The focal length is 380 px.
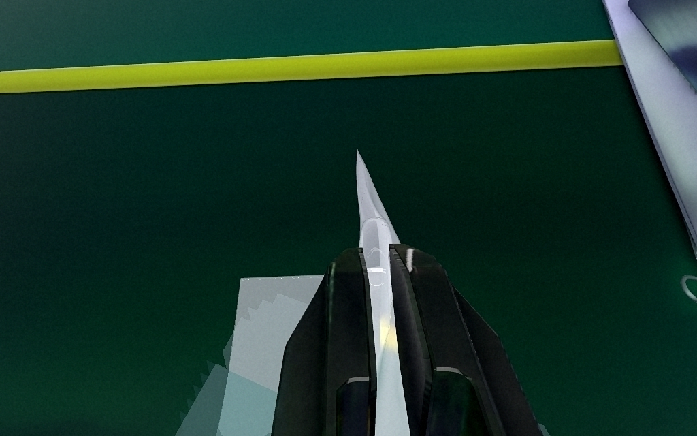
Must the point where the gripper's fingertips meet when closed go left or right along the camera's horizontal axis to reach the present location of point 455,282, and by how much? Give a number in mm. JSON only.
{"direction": "right", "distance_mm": 66}

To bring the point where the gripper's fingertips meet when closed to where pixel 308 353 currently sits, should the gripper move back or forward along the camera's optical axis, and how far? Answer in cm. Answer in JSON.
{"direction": "back", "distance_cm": 4.2}

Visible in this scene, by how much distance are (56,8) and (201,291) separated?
0.457m

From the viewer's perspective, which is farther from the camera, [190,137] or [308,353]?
[190,137]

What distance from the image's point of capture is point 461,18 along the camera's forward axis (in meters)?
0.393

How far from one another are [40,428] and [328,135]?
0.293 m

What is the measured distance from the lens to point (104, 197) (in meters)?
0.332

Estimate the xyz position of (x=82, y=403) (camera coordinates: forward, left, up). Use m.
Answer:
(0.250, 0.175, -0.122)

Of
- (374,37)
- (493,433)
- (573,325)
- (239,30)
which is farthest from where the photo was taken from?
(239,30)

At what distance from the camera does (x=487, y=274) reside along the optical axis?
265 millimetres

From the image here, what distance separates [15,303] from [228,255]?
0.547 ft

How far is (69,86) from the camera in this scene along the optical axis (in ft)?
1.319

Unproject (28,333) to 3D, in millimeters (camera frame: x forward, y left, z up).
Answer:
(278, 234, -84)

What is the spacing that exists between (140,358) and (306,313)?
24.0cm

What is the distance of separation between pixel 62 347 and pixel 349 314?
29.7cm

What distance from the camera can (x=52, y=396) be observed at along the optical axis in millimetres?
254

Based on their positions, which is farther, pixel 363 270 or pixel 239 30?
pixel 239 30

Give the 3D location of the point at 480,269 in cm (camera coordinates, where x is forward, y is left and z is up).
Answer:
(26.8, -9.3, -3.6)

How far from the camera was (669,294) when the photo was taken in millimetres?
247

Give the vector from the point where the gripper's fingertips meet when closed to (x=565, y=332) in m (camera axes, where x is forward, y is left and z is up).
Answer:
(0.132, -0.130, -0.062)

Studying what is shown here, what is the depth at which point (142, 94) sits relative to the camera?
39.2 centimetres

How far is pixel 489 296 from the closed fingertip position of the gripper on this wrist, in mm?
176

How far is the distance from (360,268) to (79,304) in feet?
0.957

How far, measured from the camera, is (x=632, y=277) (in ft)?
0.836

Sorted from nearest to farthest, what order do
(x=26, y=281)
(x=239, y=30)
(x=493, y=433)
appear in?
(x=493, y=433) → (x=26, y=281) → (x=239, y=30)

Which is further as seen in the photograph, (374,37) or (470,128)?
(374,37)

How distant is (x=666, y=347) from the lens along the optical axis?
233 millimetres
